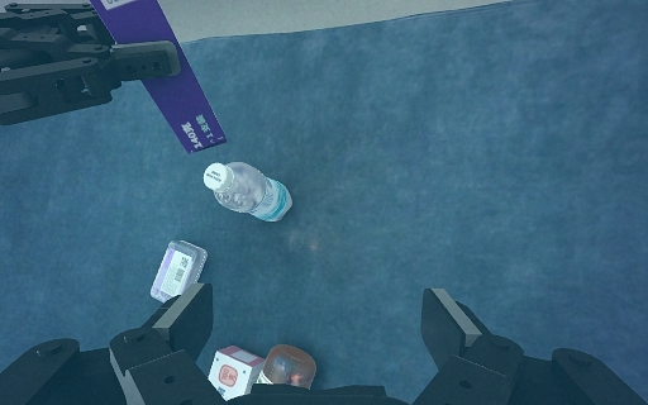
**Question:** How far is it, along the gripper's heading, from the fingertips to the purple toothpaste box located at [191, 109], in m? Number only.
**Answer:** 0.145

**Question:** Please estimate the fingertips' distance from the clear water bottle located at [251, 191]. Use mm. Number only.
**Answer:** 285

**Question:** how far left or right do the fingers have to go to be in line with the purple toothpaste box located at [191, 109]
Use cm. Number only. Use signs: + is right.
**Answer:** -9.9

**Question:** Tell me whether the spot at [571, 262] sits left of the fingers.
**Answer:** no

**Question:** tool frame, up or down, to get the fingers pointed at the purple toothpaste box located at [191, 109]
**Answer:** up

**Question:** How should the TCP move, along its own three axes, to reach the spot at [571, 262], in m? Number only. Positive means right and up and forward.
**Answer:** 0.300, -0.074, 0.254

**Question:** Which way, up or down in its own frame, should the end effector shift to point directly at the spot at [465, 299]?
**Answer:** down

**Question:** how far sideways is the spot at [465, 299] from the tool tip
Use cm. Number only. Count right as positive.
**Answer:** 18.4

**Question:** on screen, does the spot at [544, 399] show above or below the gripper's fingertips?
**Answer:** below

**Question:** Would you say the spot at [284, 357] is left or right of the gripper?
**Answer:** left

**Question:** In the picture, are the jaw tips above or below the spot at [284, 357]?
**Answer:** above

